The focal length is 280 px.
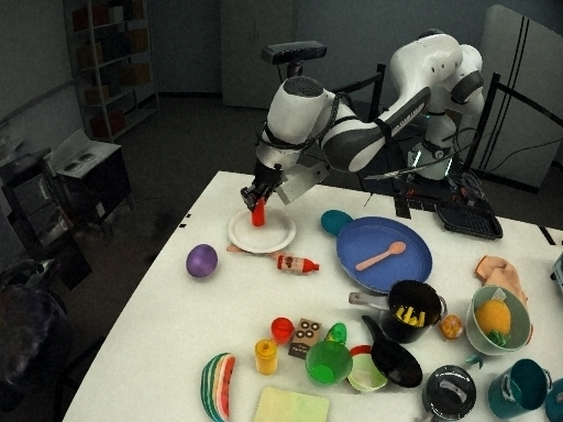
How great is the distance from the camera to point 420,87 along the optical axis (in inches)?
18.27

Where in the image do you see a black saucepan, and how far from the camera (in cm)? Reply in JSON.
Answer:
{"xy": [399, 293], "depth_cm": 54.7}

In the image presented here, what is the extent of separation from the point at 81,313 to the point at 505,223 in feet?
6.74

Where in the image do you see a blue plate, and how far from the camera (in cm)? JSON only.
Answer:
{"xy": [375, 232], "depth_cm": 74.2}

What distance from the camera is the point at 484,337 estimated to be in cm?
40.2

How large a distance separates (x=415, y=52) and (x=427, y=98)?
0.10 metres

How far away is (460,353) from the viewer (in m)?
0.46

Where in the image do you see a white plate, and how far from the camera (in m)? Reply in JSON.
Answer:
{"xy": [240, 233], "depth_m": 0.725}

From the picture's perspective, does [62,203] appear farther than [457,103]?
Yes

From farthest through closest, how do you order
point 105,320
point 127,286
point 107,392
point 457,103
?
point 127,286 > point 105,320 > point 457,103 > point 107,392

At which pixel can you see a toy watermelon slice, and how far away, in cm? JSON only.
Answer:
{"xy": [214, 401], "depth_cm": 36.4}

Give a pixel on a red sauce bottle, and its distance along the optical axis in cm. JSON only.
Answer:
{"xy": [255, 222], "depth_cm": 72.9}

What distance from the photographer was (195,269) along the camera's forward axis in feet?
1.86

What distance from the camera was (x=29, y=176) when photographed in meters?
0.95

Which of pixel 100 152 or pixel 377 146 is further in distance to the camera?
pixel 100 152

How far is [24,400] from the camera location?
0.77 meters

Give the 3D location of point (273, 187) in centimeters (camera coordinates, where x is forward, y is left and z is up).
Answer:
(66.0, 1.9, 5.5)

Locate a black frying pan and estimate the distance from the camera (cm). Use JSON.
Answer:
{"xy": [401, 368], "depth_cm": 42.6}

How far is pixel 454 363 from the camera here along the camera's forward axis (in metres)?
0.45

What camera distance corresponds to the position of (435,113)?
87.0 cm

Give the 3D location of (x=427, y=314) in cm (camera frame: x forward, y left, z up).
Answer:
(51.7, -30.8, -22.0)

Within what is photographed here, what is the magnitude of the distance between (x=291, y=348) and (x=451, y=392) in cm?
31.7

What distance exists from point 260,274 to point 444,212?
640 millimetres
